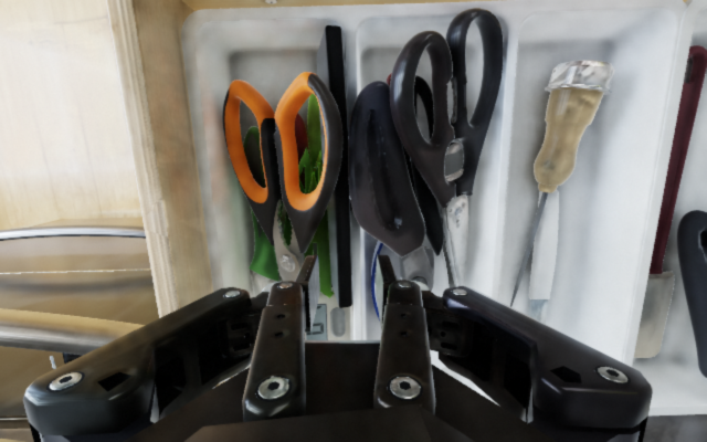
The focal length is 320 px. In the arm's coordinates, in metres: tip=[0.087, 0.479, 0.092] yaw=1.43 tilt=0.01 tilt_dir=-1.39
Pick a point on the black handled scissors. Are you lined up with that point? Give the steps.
Black handled scissors: at (454, 213)
Spot straight below the gripper: (349, 249)
Gap right in the image ≈ 0.072 m
Gap up in the image ≈ 0.020 m
Image right, in the arm's axes = (cos(yaw), sin(yaw)) = (cos(1.43), sin(1.43)) = (0.140, 0.990)
Image up, in the arm's axes = (-sin(yaw), cos(yaw)) = (-0.990, 0.140)
Move = gap right · image right + gap up · image up = 0.072 · (0.140, 0.990) + 0.020 · (-0.990, 0.140) = (-0.010, 0.074) m
Target = tip + move = (0.087, 0.479) + (-0.010, 0.074) = (0.077, 0.553) m
Length of the move = √((-0.010)² + 0.074²) = 0.075 m
Lined up (within 0.02 m)? 0.075 ≥ 0.02, so no
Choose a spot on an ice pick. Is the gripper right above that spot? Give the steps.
Ice pick: at (569, 118)
Spot straight below the gripper: (349, 249)
Gap right in the image ≈ 0.142 m
Gap up in the image ≈ 0.083 m
Image right, in the arm's axes = (cos(yaw), sin(yaw)) = (cos(1.43), sin(1.43)) = (0.140, 0.990)
Image up, in the arm's axes = (-sin(yaw), cos(yaw)) = (-0.990, 0.140)
Move = gap right · image right + gap up · image up = 0.142 · (0.140, 0.990) + 0.083 · (-0.990, 0.140) = (-0.062, 0.152) m
Target = tip + move = (0.087, 0.479) + (-0.062, 0.152) = (0.025, 0.631) m
Length of the move = √((-0.062)² + 0.152²) = 0.164 m
Lined up (within 0.02 m)? 0.164 ≥ 0.02, so no
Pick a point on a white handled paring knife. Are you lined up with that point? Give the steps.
White handled paring knife: at (548, 220)
Spot straight below the gripper: (349, 249)
Gap right in the image ≈ 0.149 m
Gap up in the image ≈ 0.011 m
Image right, in the arm's axes = (cos(yaw), sin(yaw)) = (cos(1.43), sin(1.43)) = (0.140, 0.990)
Image up, in the arm's axes = (-sin(yaw), cos(yaw)) = (-0.990, 0.140)
Move = gap right · image right + gap up · image up = 0.149 · (0.140, 0.990) + 0.011 · (-0.990, 0.140) = (0.010, 0.149) m
Target = tip + move = (0.087, 0.479) + (0.010, 0.149) = (0.097, 0.628) m
Length of the move = √(0.010² + 0.149²) = 0.149 m
Lined up (within 0.02 m)? 0.149 ≥ 0.02, so no
